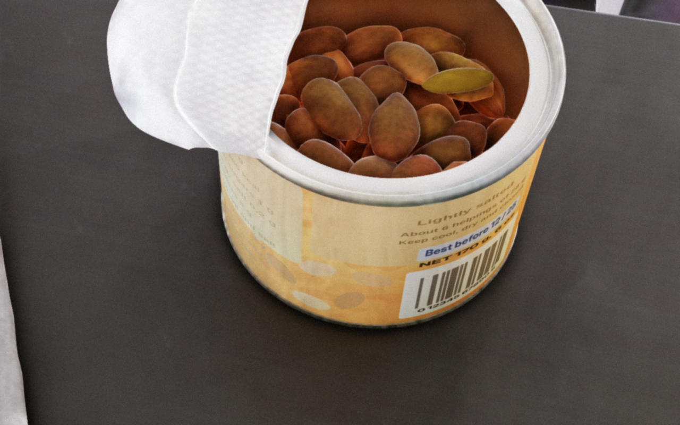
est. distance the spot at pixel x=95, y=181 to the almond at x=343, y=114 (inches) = 3.1
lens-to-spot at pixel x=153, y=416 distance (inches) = 11.0
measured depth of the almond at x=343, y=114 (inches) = 11.0
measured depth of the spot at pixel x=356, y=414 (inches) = 11.1
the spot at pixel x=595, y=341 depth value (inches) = 11.6
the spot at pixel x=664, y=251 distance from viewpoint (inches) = 12.2
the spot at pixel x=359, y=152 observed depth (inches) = 11.5
